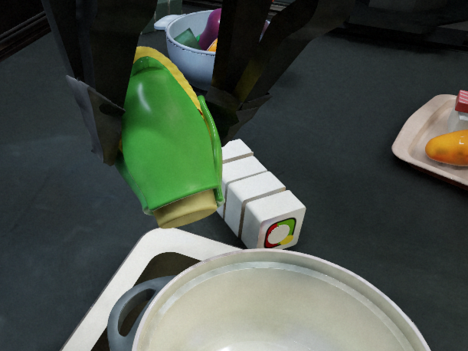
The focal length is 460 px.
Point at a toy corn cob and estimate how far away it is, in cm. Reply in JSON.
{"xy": [168, 158], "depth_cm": 16.4}
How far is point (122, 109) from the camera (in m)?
0.156
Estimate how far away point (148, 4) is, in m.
0.122
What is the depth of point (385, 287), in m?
0.313
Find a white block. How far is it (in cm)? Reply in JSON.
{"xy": [271, 231], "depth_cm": 31.6}
